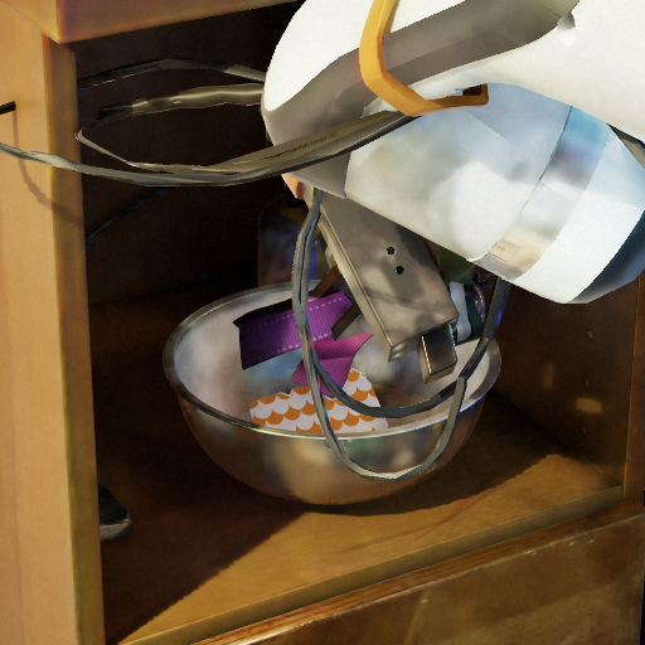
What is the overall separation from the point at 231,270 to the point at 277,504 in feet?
1.021

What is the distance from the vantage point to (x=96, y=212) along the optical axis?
1.504 meters

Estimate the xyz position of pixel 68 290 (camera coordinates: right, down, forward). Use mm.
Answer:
(-121, -15, 1074)

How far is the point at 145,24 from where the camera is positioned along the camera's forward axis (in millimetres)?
1015

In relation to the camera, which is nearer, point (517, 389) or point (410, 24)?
point (410, 24)

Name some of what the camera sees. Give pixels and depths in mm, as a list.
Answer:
- purple dog collar (276, 339): 1231 mm

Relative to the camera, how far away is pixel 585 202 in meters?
0.922

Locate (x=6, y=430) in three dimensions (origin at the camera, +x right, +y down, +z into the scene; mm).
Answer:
(-167, 57, 1186)

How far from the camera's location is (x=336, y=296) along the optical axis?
4.010 feet

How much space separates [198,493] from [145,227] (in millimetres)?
273

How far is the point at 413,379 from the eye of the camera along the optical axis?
54.51 inches

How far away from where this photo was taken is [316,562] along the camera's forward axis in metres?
1.251

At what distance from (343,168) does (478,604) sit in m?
0.427

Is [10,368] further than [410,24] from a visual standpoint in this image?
Yes

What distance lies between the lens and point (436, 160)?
0.913 m

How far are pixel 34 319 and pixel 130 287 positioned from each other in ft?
1.428

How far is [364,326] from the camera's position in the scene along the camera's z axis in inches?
47.49
